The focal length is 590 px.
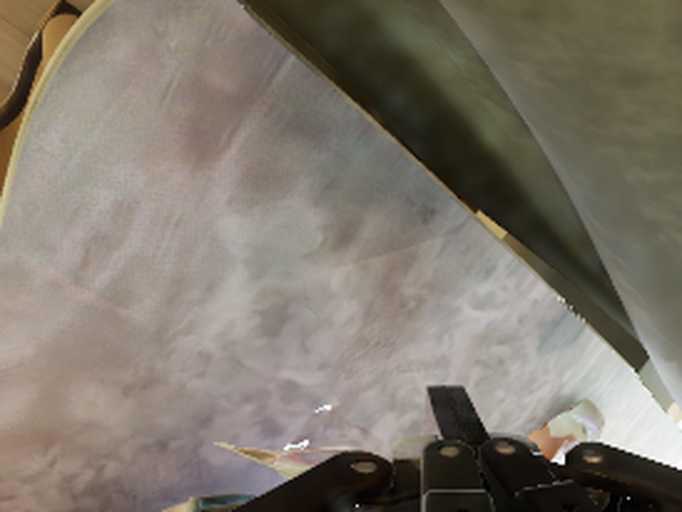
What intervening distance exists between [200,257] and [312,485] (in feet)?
0.265

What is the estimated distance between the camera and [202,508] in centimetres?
17.3

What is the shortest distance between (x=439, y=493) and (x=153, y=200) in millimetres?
103

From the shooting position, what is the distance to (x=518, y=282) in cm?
24.0

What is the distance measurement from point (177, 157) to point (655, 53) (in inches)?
4.59

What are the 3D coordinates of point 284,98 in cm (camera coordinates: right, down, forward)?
(-1.5, -4.3, 15.5)

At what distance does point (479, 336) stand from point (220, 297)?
0.119m

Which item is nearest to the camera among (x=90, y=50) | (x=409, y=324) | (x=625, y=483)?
(x=625, y=483)

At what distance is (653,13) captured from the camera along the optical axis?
0.319 feet

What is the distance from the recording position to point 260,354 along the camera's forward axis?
0.626ft

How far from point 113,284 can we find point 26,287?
0.025 meters

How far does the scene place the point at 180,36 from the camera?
0.134m

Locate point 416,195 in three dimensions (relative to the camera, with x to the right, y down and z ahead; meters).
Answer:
(0.025, -0.020, 0.192)

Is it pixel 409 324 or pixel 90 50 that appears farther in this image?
pixel 409 324

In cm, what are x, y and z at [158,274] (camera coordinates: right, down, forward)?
(-5.1, 0.5, 16.0)

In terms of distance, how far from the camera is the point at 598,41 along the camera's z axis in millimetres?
114

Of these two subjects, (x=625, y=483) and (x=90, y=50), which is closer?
(x=625, y=483)

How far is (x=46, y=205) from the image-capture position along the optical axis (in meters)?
0.136

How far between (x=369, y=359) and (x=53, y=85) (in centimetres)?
14.4

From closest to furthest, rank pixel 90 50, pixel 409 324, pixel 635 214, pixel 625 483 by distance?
pixel 625 483
pixel 90 50
pixel 635 214
pixel 409 324

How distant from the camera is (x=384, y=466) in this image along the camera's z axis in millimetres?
113

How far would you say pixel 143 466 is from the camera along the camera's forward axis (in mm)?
188

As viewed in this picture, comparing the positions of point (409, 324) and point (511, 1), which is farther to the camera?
point (409, 324)
